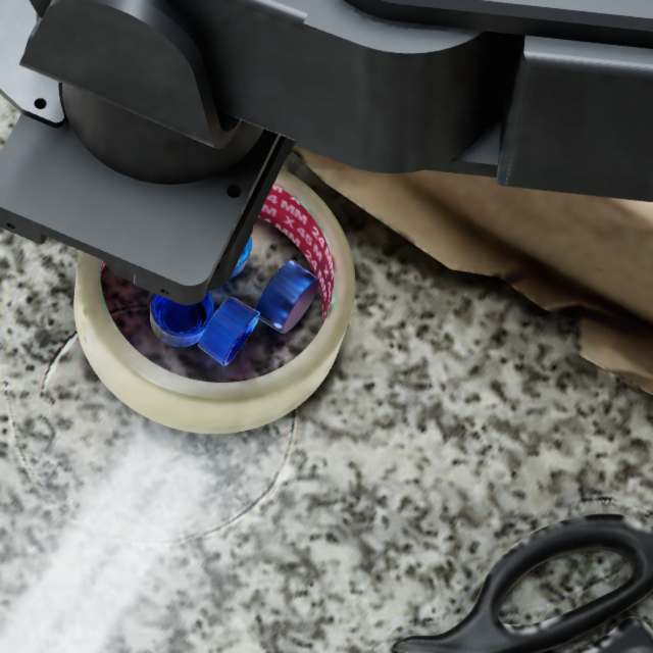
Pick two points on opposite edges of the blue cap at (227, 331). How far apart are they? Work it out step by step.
Actual size: about 2.0 cm
Endpoints: (211, 356), (245, 304)
Size in pixels = sqrt((245 - 211)^2 + (356 - 304)^2) = 62 px
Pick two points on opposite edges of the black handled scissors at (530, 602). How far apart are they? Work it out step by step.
Actual size: about 3.3 cm
Endpoints: (503, 554), (556, 647)
Size in pixels = sqrt((556 - 503)^2 + (647 - 554)^2) = 107 px
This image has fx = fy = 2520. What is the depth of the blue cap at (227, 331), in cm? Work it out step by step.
Depth = focal length * actual size / size in pixels = 2520 * 2.0 / 62 = 81.3 cm
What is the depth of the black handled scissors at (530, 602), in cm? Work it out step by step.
Depth = focal length * actual size / size in pixels = 2520 * 3.3 / 107 = 77.7 cm
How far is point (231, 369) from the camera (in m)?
0.81
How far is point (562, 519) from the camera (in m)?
0.81
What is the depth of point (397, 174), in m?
0.81
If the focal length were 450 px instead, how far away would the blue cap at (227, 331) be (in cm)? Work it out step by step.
Depth = focal length * actual size / size in pixels = 450 * 2.0 / 62 = 14.5 cm
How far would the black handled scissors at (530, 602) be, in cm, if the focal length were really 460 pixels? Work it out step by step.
Depth = focal length * actual size / size in pixels = 460 * 3.3 / 107 = 14.2 cm
